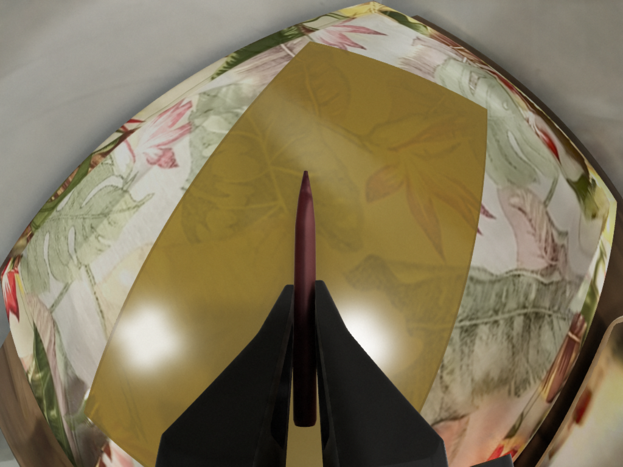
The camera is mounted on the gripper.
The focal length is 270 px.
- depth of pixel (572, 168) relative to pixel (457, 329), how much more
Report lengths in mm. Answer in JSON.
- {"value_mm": 36}
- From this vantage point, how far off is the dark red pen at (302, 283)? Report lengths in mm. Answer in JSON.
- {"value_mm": 106}
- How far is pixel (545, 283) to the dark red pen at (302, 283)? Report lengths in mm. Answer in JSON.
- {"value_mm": 146}
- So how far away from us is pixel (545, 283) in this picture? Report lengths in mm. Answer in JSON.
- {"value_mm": 118}
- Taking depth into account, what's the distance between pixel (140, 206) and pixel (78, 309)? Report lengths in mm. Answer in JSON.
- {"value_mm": 74}
